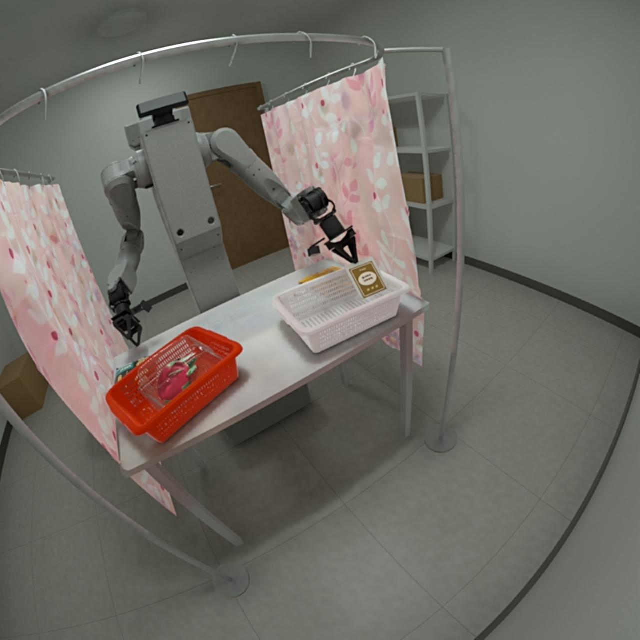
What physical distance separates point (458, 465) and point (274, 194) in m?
1.413

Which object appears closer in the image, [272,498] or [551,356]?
[272,498]

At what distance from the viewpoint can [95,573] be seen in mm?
873

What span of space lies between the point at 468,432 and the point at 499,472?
0.856ft

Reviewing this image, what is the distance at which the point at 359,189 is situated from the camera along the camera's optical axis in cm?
96.3

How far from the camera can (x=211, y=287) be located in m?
1.206

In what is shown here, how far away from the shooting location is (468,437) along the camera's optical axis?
4.269 feet

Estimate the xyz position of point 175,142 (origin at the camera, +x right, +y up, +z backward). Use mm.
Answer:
(-484, 595, -856)

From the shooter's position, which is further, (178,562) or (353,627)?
(178,562)

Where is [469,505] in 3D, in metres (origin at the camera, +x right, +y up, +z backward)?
(0.609, -0.756, -1.026)

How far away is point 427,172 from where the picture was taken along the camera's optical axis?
2.161 metres

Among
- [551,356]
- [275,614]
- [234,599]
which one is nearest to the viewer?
[275,614]

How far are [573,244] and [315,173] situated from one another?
1.942m

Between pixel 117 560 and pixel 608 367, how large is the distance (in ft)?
9.532

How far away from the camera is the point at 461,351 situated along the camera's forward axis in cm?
179.4

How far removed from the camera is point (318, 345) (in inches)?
33.16

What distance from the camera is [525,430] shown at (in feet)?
4.039
